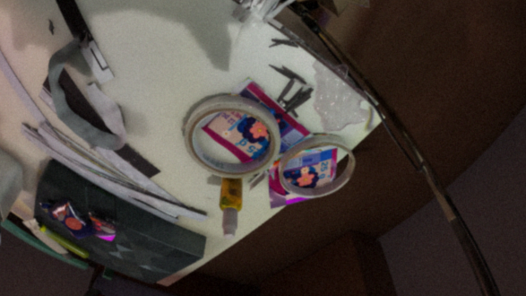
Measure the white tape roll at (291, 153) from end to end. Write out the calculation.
Physical size: about 8.4 cm
Edges: (281, 184), (350, 149)
Size in the image = sqrt((350 - 281)^2 + (184 - 149)^2) = 77 px
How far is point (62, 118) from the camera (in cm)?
21.0
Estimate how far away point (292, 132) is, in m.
0.25
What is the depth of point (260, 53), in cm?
21.0
